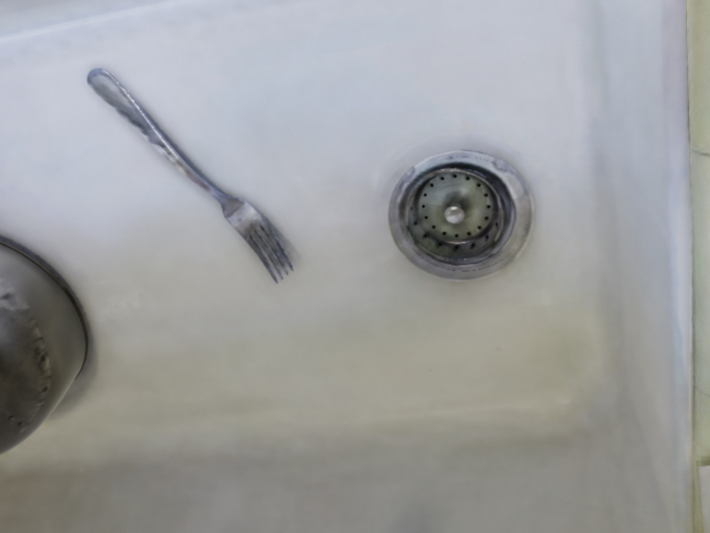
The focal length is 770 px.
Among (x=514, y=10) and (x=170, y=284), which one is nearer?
(x=514, y=10)

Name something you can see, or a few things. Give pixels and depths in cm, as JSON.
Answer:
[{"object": "silver fork", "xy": [247, 215], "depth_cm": 62.6}, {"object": "sink drain strainer", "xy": [456, 201], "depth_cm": 61.9}]

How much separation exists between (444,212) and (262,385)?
237 millimetres

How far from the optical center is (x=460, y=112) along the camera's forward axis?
22.19 inches

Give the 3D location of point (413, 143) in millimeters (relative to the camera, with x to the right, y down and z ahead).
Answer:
(44, -93, 582)

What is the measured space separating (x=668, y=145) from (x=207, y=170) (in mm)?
355

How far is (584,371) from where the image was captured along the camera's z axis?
25.74 inches

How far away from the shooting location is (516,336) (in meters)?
0.649

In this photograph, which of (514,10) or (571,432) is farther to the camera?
(571,432)

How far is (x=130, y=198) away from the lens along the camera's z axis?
63.6 centimetres

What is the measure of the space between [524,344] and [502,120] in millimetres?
198

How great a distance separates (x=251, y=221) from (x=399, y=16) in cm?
20.0

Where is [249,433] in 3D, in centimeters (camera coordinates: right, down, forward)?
(-10.0, 15.8, 73.4)

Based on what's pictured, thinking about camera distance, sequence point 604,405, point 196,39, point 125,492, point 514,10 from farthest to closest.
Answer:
1. point 125,492
2. point 604,405
3. point 196,39
4. point 514,10

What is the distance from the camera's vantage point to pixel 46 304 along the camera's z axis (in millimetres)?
653

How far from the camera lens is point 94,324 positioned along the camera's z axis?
0.705 meters

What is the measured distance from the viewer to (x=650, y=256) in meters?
0.466

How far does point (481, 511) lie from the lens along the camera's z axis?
627 mm
